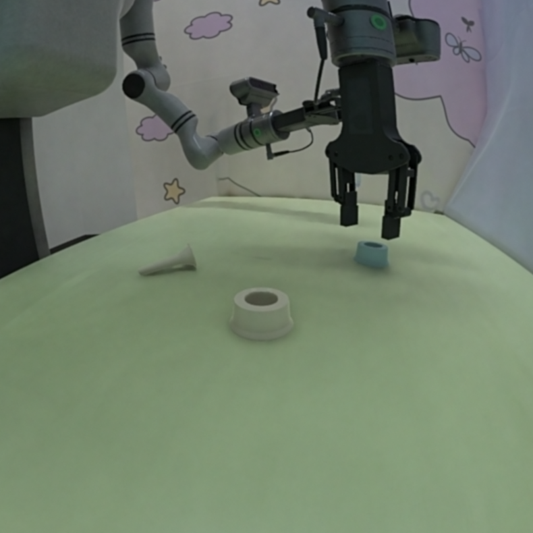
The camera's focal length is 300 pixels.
Q1. Would the beige coupler ring at <263, 322> go between two walls 1.8 cm apart? Answer yes or no.
A1. no

Q2. How far does the camera sit from the teal coupler ring at <367, 254>?
A2. 24.4 cm

Q3. Give me the range from the camera to the beige coupler ring at <263, 322>.
A3. 14.7 cm

